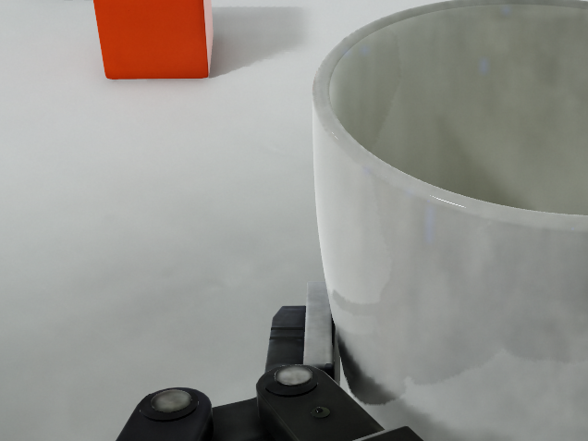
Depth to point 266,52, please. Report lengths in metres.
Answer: 0.387 metres.
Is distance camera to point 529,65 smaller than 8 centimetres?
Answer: No.
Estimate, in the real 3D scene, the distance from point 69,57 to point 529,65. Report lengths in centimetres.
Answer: 28.4 centimetres.
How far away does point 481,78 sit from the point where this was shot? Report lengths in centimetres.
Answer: 15.2 centimetres.
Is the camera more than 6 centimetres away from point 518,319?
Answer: Yes.
